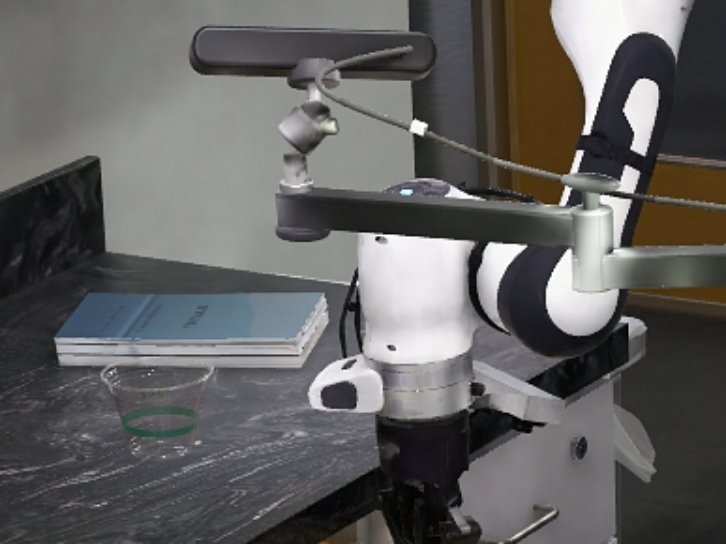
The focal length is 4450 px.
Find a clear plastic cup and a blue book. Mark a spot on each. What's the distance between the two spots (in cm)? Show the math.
Clear plastic cup: at (151, 409), depth ≈ 385.9 cm
Blue book: at (147, 319), depth ≈ 420.3 cm
Gap across the image ≈ 8.5 cm
Depth gap = 420.3 - 385.9 = 34.4 cm
Straight-line distance = √(gap across the image² + depth gap²) = √(8.5² + 34.4²) = 35.4 cm
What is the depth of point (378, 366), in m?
3.537
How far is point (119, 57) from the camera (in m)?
4.526
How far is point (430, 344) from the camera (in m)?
3.522
